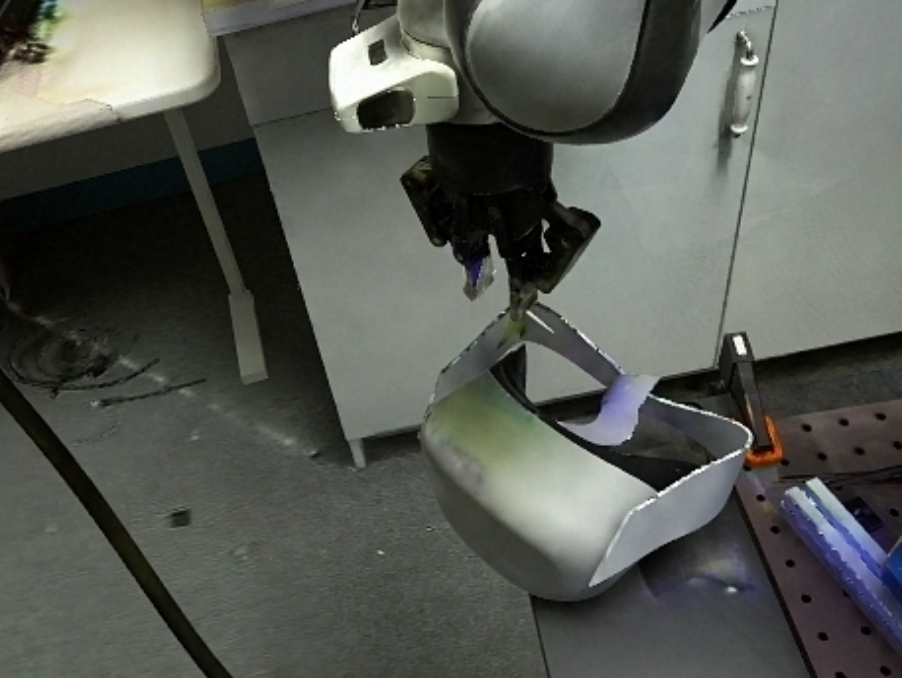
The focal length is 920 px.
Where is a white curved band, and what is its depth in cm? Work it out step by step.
Position in the image: (518, 493)
Opposite edges: (435, 388), (679, 536)
Span in pixels = √((679 − 435)² + (536 − 388)²) = 285 px
True span ≈ 18.7 cm
Depth = focal length × true span / span in pixels = 920 × 18.7 / 285 = 60.4 cm
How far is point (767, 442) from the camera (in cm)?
64.2
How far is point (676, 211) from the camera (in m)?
1.238
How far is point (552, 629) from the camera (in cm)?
61.5
